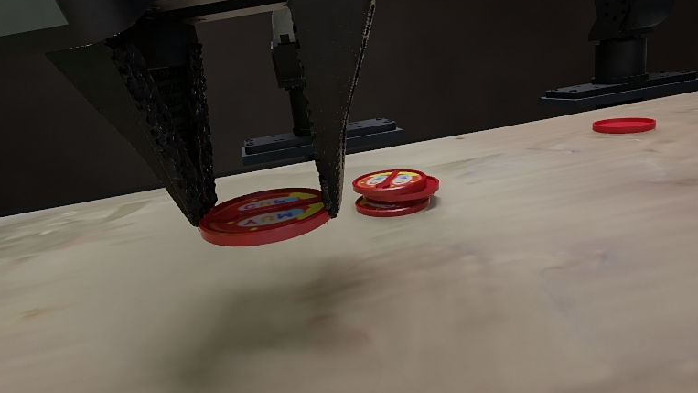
[request] camera distance: point column 148, row 98 less than the red lid at pixel column 282, row 207? True or false?
[reply] true
[request] distance between the red lid at pixel column 282, row 207 and point column 134, row 68? Measure in cm. Tell me briefly.
[reply] Around 6.8 cm, point to point.
[request] Between point column 301, row 59 and point column 349, row 36, how far is it? Measure in cm. Tell me briefly.
[reply] Looks like 1.4 cm.
[request] From the camera, how far is point column 134, row 68? Measure in cm. Tell me briefly.
[reply] Roughly 12.5 cm from the viewpoint.
[request] Tell me how far into the scene point column 349, row 36 sits, measured from the camera. Measure in cm. Tell me briefly.
[reply] Approximately 11.2 cm.
[request] what depth is point column 663, row 77 at
Measure in cm. Tell me briefly.
[reply] 65.2 cm.
[request] What's the camera-distance offset of point column 640, row 84 beyond point column 301, row 59? Measure in cm. Tell me briefly.
[reply] 52.6 cm, approximately.
